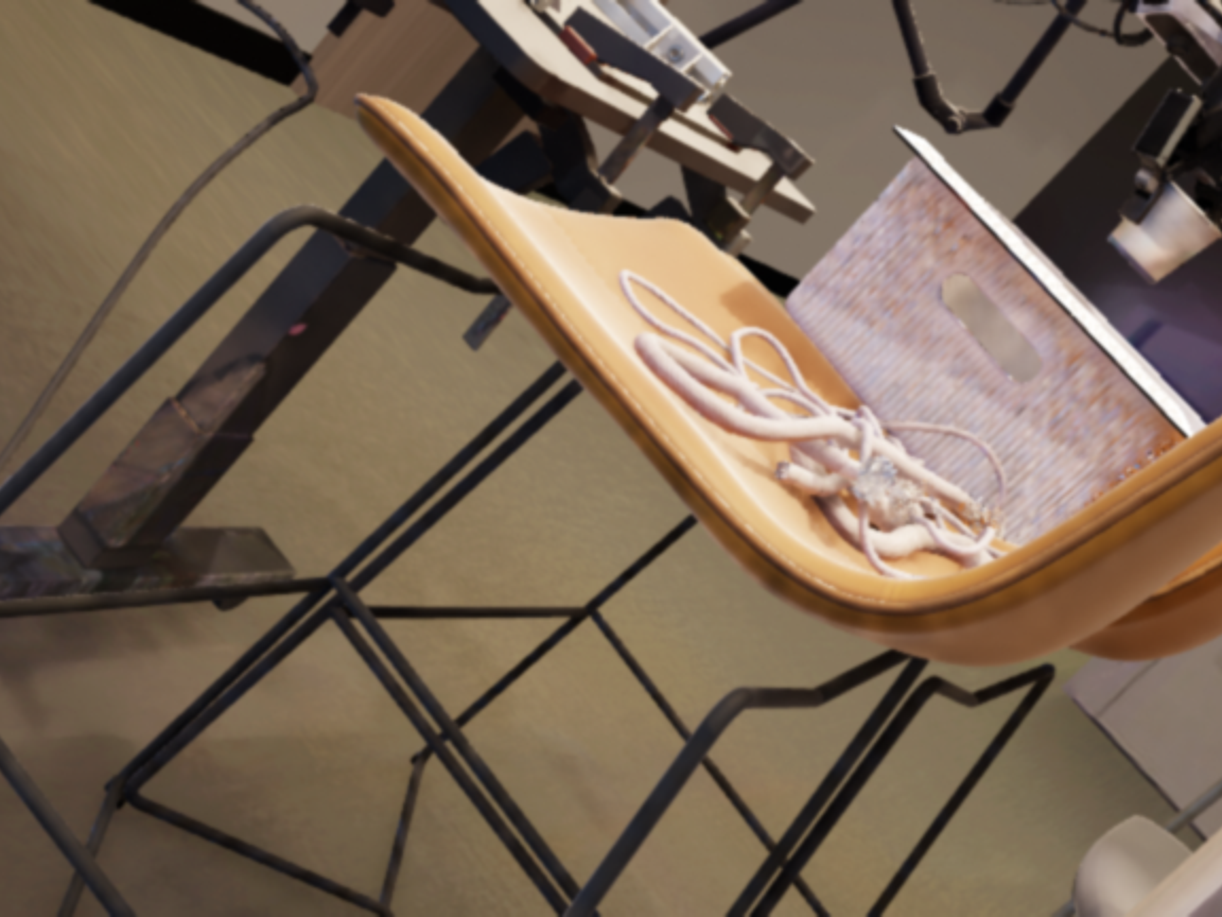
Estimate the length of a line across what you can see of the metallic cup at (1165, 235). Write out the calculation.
Physical size ≈ 6.8 cm
Opposite edges: (1132, 265), (1196, 208)
Size in pixels = √((1196 - 1132)² + (265 - 208)²) = 86 px
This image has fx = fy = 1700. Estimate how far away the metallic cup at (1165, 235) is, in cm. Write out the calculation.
Distance = focal length · physical size / size in pixels = 1700 · 6.8 / 86 = 134.4 cm
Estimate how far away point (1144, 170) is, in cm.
136.6
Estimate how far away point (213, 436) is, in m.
1.546
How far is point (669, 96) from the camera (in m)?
1.253
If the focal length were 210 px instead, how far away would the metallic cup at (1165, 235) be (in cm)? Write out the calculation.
Distance = focal length · physical size / size in pixels = 210 · 6.8 / 86 = 16.6 cm
